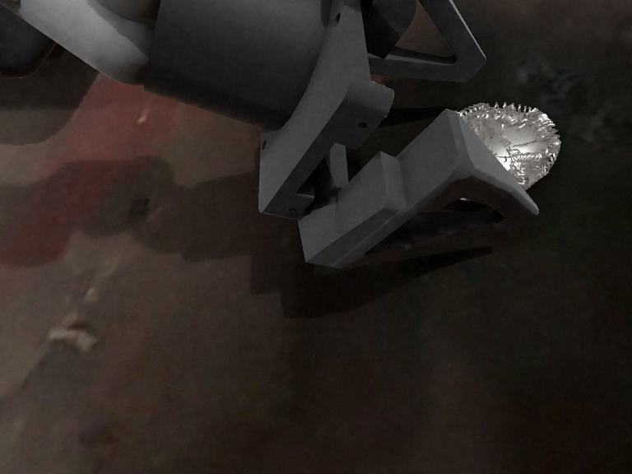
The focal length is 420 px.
Camera distance of the point at <361, 148>? Round it. Tell me briefly.
Its depth is about 25 cm.

Tell me the distance from the camera to the point at <435, 318>. Round it. Tell me briefly.
The point at <435, 318> sits about 19 cm away.

depth from camera for the point at <64, 132>
Round it. Tell me briefly.
Its depth is about 36 cm.

Find the distance between the point at <454, 418> and the camera. Round it. Tell me briefly.
17 cm from the camera.

how far away is the point at <209, 170> from the camera in this shot
Round it. Tell me briefly.
The point at <209, 170> sits about 28 cm away.

Distance of the point at <542, 17> from the lens? Round it. Tell me briefly.
Depth: 25 cm.

Along the viewing direction, how far away is the point at <436, 100>? Round it. Tell me briefly.
That's 25 cm.

how far away is the point at <209, 170> from the point at <454, 418>
Round it. Tell me briefly.
~21 cm

